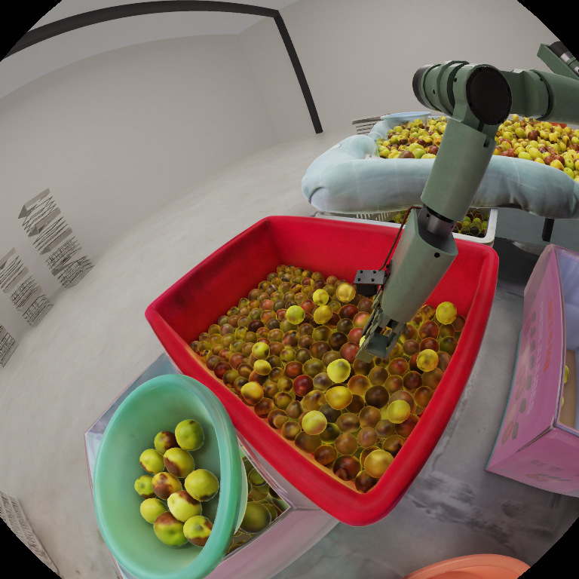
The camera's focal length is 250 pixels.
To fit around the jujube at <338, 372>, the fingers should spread 1.4 in.
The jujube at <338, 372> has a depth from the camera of 13.4 in.
